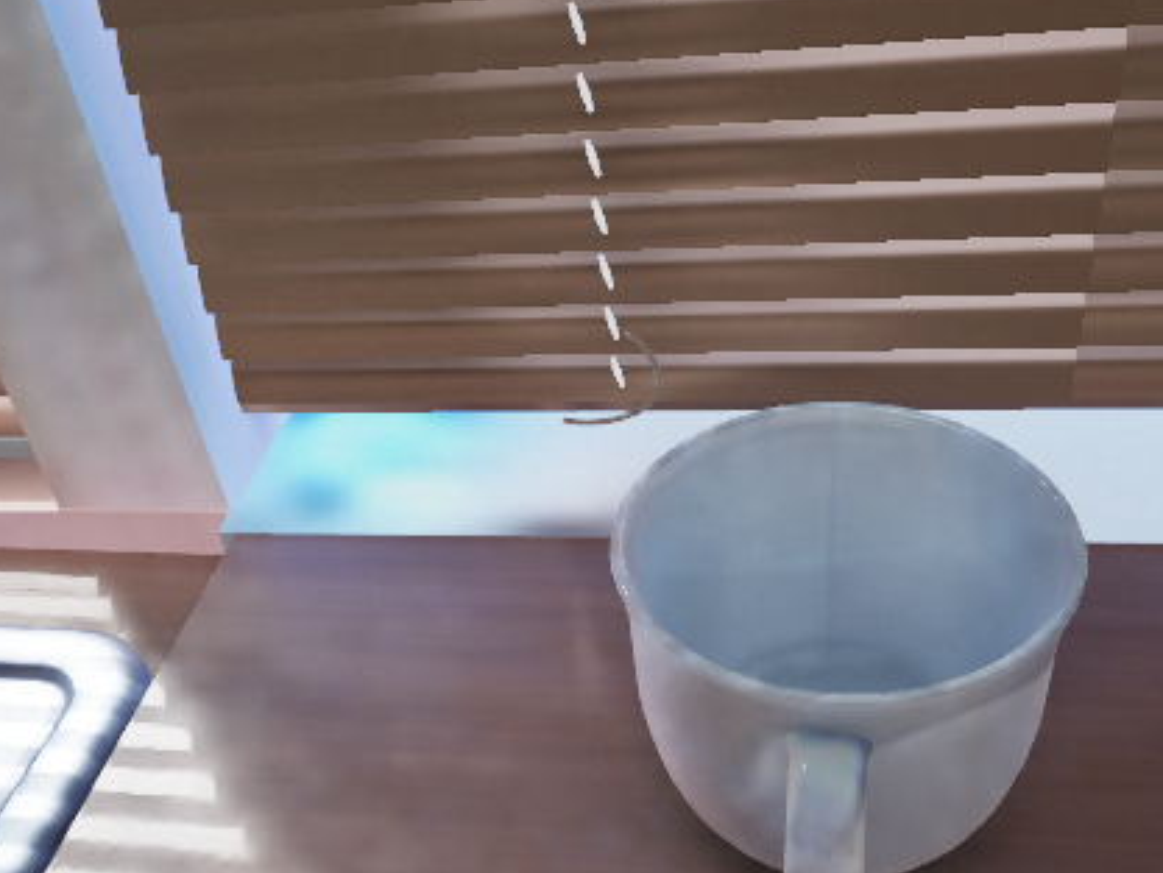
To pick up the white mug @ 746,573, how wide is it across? 4.5 inches
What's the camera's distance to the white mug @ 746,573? 13.1 inches
